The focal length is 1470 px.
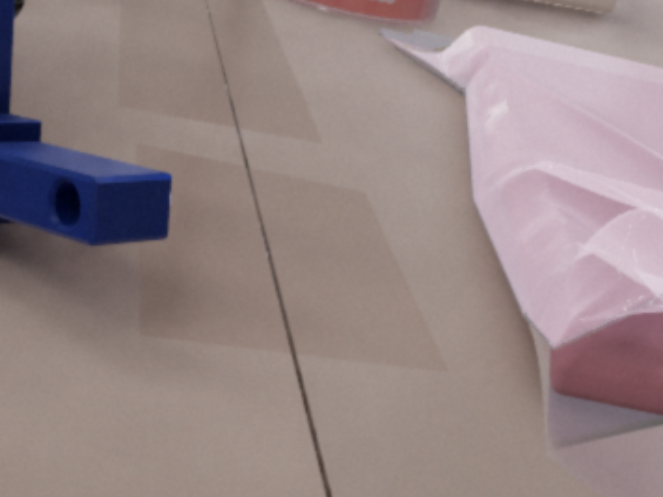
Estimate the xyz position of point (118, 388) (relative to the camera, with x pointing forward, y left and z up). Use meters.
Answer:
(0.243, 0.035, -0.023)

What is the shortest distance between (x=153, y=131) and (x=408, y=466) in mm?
174

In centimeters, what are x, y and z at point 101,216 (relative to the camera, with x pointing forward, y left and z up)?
(24.9, 3.9, 0.5)

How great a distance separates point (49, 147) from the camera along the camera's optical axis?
0.278 metres

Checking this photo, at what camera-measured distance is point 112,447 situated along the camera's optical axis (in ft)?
0.733

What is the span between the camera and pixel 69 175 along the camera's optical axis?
9.89 inches

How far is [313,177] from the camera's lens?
1.259ft

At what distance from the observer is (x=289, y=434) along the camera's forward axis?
0.242 m

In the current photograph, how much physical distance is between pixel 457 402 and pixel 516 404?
1.3 cm

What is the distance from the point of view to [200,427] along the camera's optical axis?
0.237 meters

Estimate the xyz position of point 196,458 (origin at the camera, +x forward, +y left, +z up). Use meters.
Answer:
(0.226, 0.021, -0.032)

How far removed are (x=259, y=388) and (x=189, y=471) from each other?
3.6 cm

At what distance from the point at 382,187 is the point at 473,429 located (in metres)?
0.139

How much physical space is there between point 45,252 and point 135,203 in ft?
0.148

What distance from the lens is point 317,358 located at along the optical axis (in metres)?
0.274

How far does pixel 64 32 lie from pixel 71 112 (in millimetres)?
92

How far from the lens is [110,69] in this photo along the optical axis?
44.1 cm

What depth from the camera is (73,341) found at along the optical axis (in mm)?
256
